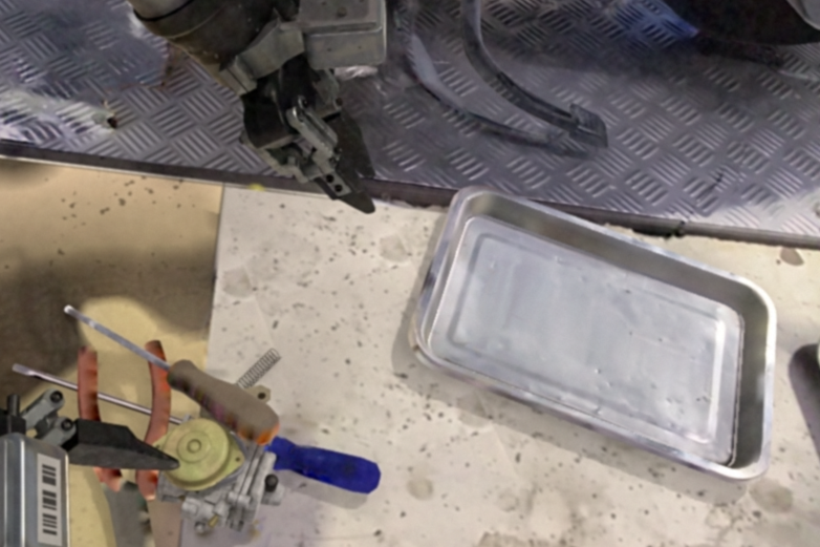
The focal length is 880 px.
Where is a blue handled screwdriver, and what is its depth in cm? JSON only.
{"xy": [349, 478], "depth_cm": 64.9}
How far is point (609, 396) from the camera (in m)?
0.75
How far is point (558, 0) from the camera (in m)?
1.05
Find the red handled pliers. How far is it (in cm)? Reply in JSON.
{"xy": [126, 501], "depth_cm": 62.7}
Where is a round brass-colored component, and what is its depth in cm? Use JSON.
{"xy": [201, 454], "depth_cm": 57.8}
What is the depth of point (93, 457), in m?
0.39
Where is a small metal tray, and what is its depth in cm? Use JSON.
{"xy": [672, 321], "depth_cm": 80.3}
